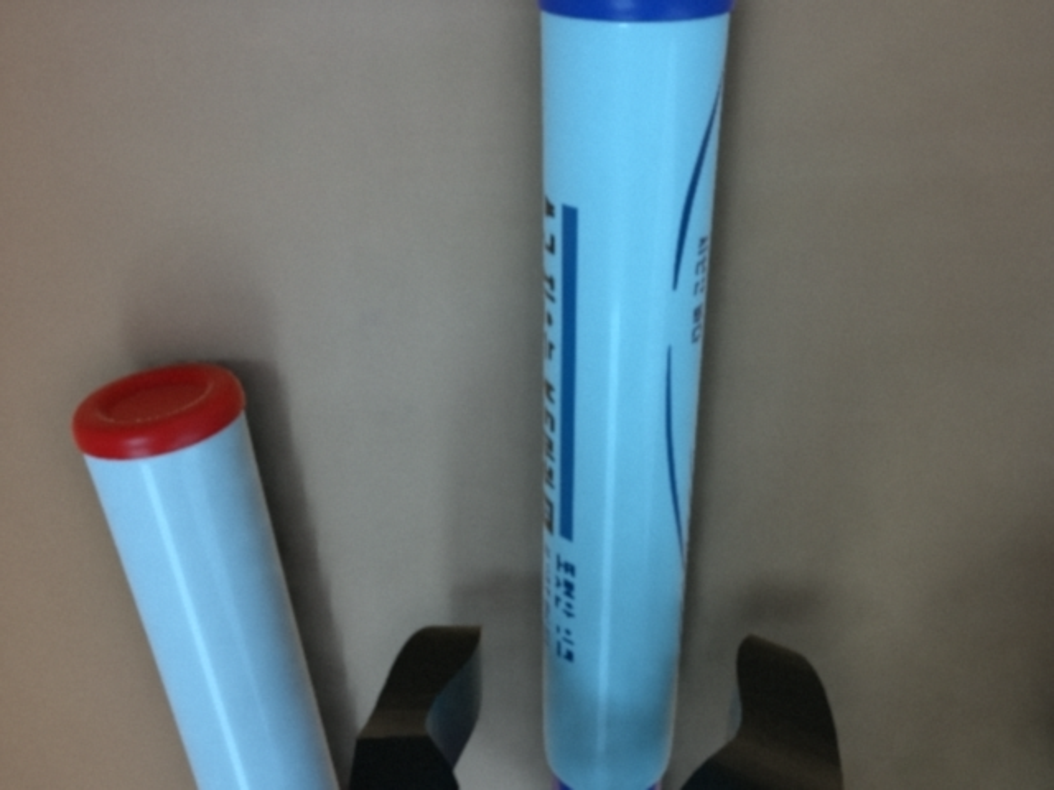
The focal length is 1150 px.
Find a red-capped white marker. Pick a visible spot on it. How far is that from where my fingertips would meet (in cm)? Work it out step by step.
Where the fingertips would meet: pixel (595, 637), depth ≈ 14.8 cm
Red-capped white marker: pixel (196, 502), depth ≈ 13.0 cm
Ahead = object depth - fingertip depth = 13.0 - 14.8 = -1.8 cm
Right of the fingertips ≈ -4.6 cm
Down from the fingertips ≈ -1.9 cm
Distance = √(ahead² + right² + down²) = √((-1.8)² + (-4.6)² + (-1.9)²) = 5.3 cm
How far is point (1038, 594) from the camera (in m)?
0.144
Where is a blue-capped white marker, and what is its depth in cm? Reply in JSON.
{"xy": [616, 283], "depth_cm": 11.3}
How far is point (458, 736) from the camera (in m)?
0.139
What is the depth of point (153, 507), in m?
0.129
